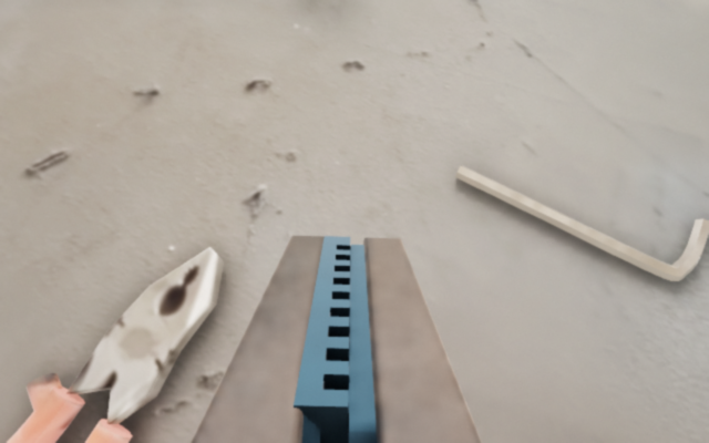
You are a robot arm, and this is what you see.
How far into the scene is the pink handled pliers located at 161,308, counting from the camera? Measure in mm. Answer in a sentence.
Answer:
The pink handled pliers located at 161,308 has a depth from the camera of 212 mm.
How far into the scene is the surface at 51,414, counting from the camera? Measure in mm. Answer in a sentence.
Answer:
The surface at 51,414 has a depth from the camera of 193 mm.
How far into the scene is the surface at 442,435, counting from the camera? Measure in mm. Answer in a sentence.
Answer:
The surface at 442,435 has a depth from the camera of 33 mm.
